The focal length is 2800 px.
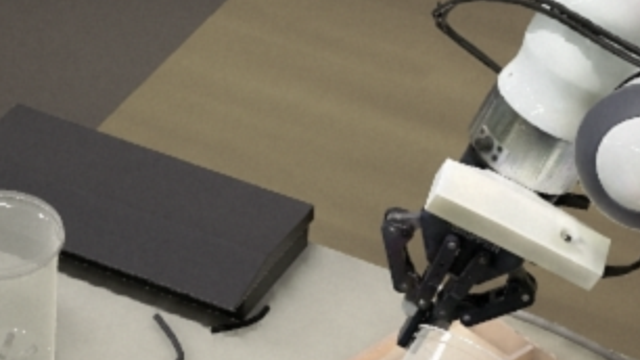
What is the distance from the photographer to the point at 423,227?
2074 millimetres

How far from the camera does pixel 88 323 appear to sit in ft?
7.771

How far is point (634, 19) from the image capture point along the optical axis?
1945mm

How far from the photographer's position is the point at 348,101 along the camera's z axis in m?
3.893

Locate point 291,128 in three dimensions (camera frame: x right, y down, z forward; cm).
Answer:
(-3.9, -7.0, 383.6)

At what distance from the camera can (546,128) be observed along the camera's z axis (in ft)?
6.516

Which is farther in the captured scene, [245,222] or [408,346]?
[245,222]

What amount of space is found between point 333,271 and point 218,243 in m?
0.118

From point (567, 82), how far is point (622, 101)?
92 millimetres

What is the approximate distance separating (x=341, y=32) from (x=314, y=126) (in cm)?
23.6

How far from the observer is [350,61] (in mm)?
3971

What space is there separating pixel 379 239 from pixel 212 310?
1.275m

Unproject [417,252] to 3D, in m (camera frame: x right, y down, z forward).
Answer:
(0.126, 0.093, 3.629)

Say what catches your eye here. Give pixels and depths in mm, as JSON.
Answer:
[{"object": "dark flat box", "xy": [224, 258], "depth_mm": 2366}]

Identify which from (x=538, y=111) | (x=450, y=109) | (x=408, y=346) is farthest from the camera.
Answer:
(x=450, y=109)

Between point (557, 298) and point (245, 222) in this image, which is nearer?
point (245, 222)

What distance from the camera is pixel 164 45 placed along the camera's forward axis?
3.987 meters

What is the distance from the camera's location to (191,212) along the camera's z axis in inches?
94.86
